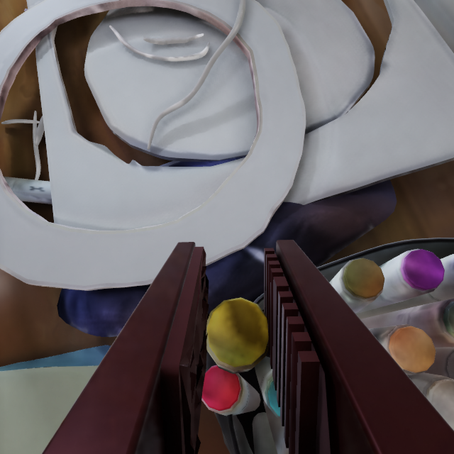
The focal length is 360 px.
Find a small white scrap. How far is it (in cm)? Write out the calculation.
Location: (183, 40)
Opposite edges: (146, 41), (197, 38)
Size in pixels = sqrt((197 - 146)**2 + (41 - 38)**2) = 51 px
True size ~ 4.1 cm
Distance from the camera = focal length * true size / size in pixels = 360 * 4.1 / 51 = 28.9 cm
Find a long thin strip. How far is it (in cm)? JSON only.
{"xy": [236, 28], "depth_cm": 25.9}
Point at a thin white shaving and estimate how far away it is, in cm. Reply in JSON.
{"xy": [35, 126], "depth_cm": 28.9}
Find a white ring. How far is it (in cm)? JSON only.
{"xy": [235, 213], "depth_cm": 21.6}
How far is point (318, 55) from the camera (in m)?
0.269
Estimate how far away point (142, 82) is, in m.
0.276
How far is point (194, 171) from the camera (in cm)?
23.7
